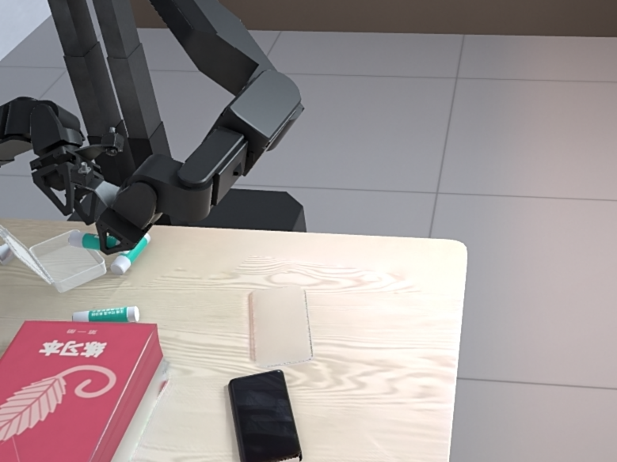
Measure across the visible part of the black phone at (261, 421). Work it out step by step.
Physical size ≈ 8.2 cm
Opposite edges: (234, 428), (293, 415)
Size in the image = √((293 - 234)² + (428 - 415)²) = 60 px
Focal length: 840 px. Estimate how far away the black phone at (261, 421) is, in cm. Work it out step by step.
Distance from the camera = focal length · physical size / size in the image = 840 · 8.2 / 60 = 114.8 cm
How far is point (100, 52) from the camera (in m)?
1.774
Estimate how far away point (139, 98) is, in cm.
176.0
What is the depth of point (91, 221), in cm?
137.3
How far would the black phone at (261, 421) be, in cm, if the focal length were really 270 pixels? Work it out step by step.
Distance from the camera = focal length · physical size / size in the image = 270 · 8.2 / 60 = 36.9 cm
